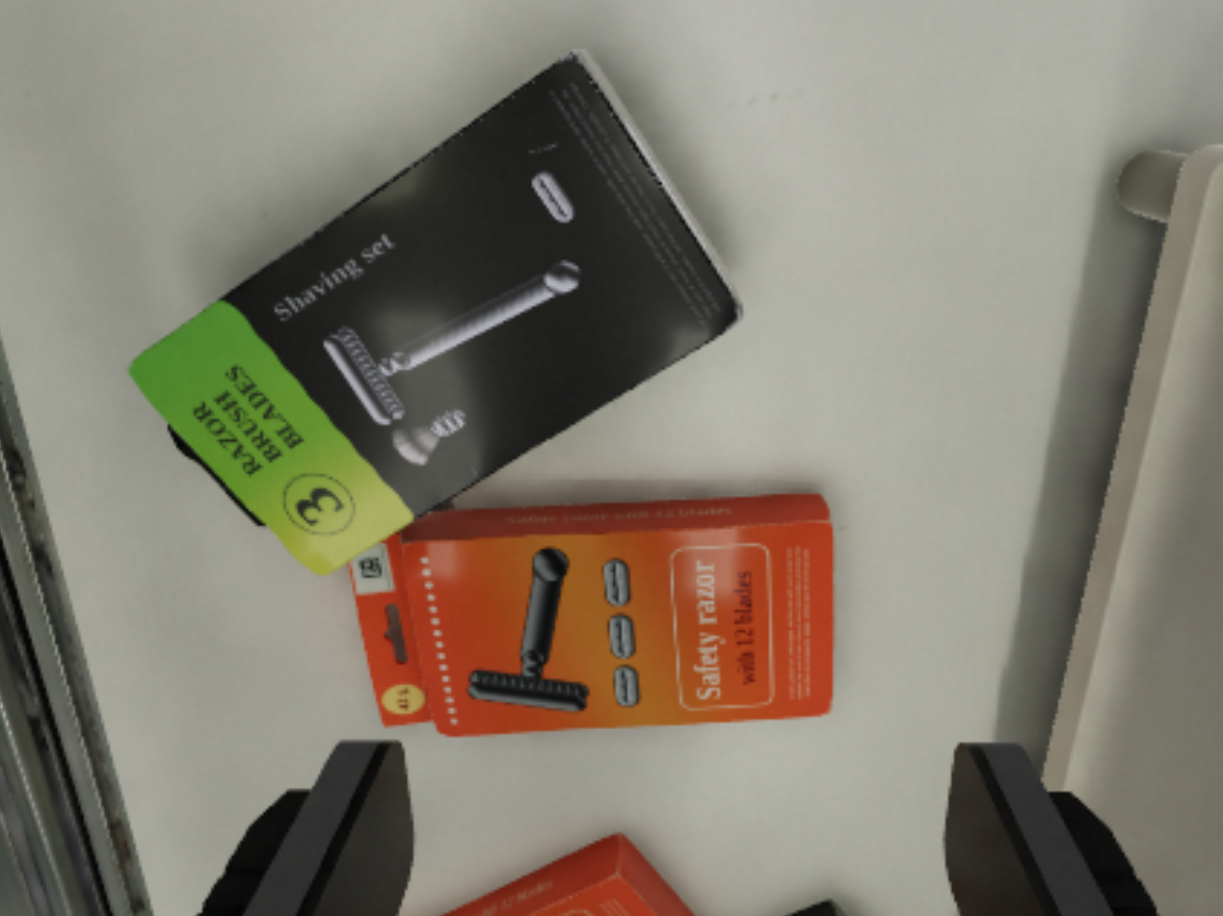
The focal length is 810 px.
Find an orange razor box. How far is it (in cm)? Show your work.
Location: (669, 588)
Edges: (361, 627), (832, 605)
Size in the image = √((832 − 361)² + (627 − 605)²) = 472 px
Actual size ≈ 20.0 cm
Distance from the camera = focal length × actual size ÷ size in the image = 810 × 20.0 ÷ 472 = 34.3 cm
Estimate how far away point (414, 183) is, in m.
0.246
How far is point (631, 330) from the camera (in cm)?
26.4
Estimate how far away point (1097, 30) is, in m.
0.288
